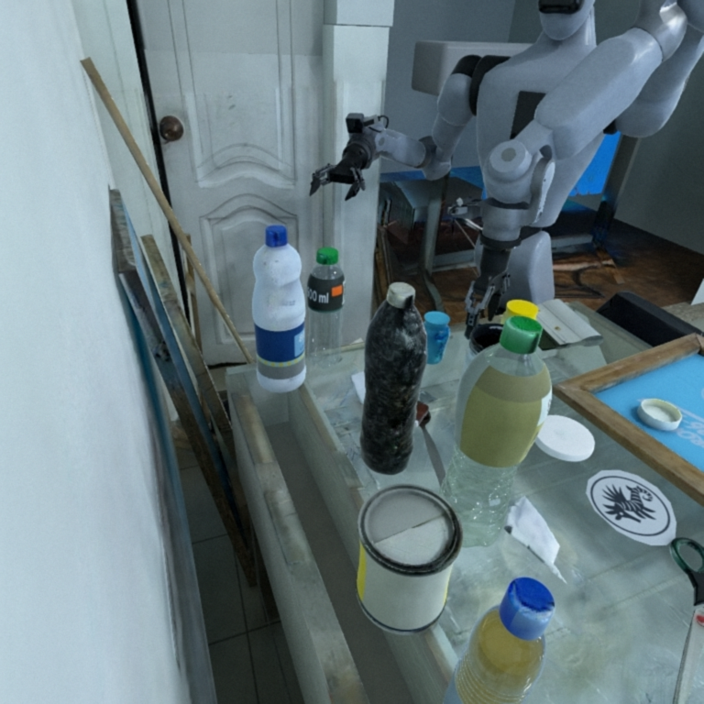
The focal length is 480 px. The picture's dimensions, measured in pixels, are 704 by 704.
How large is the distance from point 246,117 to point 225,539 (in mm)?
1292

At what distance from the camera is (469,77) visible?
117.4 centimetres

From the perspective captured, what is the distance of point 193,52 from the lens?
54.29 inches

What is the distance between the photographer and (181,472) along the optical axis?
1.660m

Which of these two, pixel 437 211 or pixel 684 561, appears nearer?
pixel 684 561

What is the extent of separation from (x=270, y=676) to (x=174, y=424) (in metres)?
0.972

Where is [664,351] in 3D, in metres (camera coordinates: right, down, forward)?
(0.584, -0.001, 0.905)

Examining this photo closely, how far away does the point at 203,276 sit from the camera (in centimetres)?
134.8

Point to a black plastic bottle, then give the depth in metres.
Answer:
(405, 337), 0.530 metres

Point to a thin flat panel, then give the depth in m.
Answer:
[141,300], 0.784 m

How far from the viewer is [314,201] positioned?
1.669 m

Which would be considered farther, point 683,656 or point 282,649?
point 282,649

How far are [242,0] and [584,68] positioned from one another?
1.047 m

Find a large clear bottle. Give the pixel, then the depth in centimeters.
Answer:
[484, 468], 48.8 centimeters

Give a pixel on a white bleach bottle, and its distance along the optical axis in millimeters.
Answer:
(283, 276), 678 millimeters

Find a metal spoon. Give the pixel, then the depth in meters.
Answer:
(437, 466), 0.664 meters

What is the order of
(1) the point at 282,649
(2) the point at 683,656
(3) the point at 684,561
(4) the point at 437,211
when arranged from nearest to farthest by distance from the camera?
1. (2) the point at 683,656
2. (3) the point at 684,561
3. (1) the point at 282,649
4. (4) the point at 437,211

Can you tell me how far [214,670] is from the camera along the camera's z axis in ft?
3.848

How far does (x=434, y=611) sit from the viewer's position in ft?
1.585

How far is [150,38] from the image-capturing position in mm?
1346

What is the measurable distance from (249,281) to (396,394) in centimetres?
134.2

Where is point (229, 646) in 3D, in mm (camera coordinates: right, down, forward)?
(-308, 743, 1218)
